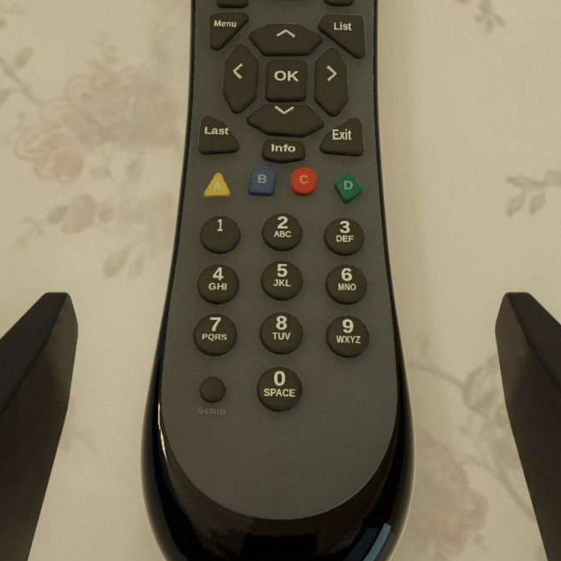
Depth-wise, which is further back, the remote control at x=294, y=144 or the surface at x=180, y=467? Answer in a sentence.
Of the remote control at x=294, y=144 and the surface at x=180, y=467, the camera is farther from the remote control at x=294, y=144.

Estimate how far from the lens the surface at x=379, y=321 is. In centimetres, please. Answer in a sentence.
Along the camera's viewing axis, the surface at x=379, y=321 is 14.6 cm out.

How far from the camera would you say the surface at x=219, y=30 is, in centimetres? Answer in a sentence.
The estimated depth of the surface at x=219, y=30 from the camera is 17.3 cm.

